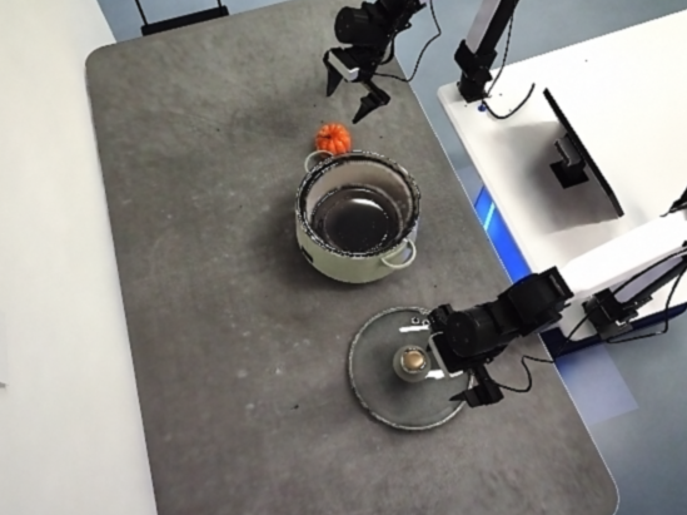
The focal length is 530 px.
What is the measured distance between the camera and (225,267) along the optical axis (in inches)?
43.48

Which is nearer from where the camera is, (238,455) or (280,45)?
(238,455)

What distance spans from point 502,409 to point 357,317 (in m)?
0.318

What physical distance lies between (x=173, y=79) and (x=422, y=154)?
0.652m

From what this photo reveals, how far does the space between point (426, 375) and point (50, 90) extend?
907 mm

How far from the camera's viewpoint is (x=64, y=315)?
0.764 meters

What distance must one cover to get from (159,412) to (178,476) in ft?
0.396

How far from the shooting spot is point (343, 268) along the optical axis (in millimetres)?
1011

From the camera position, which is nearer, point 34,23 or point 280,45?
point 34,23

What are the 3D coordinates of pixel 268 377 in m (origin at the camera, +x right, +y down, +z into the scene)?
(-0.144, 0.230, 1.008)

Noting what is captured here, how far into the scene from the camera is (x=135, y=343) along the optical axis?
1032mm

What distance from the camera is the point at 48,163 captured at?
88.5 cm

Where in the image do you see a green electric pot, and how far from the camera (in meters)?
(357,242), 1.078 meters

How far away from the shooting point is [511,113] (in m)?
1.259

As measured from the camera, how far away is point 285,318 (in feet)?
3.472

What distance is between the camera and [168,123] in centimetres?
126.4

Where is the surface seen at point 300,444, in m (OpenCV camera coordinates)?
(-0.078, 0.338, 0.958)

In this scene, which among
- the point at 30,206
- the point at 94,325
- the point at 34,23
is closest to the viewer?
the point at 30,206
